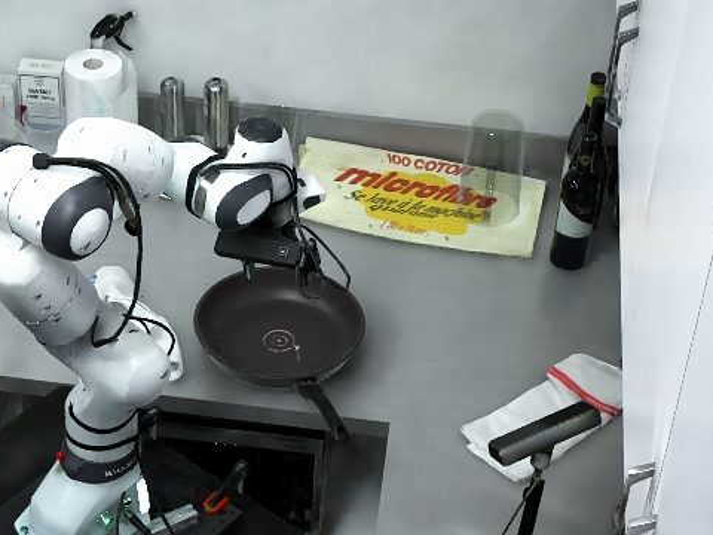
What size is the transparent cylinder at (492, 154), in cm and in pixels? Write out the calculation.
True span ≈ 23.6 cm
Opposite edges: (486, 227), (496, 108)
Apparent span = sqrt((496 - 486)^2 + (227 - 108)^2) = 119 px
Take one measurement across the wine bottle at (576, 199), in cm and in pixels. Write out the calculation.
True span ≈ 7.4 cm
Opposite edges: (558, 197), (597, 203)
Apparent span = sqrt((597 - 558)^2 + (203 - 197)^2) = 39 px
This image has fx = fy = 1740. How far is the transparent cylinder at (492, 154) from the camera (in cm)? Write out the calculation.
Depth = focal length * true span / apparent span = 1740 * 23.6 / 119 = 345.1 cm
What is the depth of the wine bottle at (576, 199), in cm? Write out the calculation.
Depth = focal length * true span / apparent span = 1740 * 7.4 / 39 = 330.2 cm
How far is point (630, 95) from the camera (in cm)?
276.6
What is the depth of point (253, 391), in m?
3.114
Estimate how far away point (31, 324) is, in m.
2.399
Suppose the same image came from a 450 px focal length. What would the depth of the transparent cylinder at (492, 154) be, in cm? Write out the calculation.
Depth = focal length * true span / apparent span = 450 * 23.6 / 119 = 89.2 cm
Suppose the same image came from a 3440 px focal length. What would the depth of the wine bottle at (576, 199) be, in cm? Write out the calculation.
Depth = focal length * true span / apparent span = 3440 * 7.4 / 39 = 652.7 cm
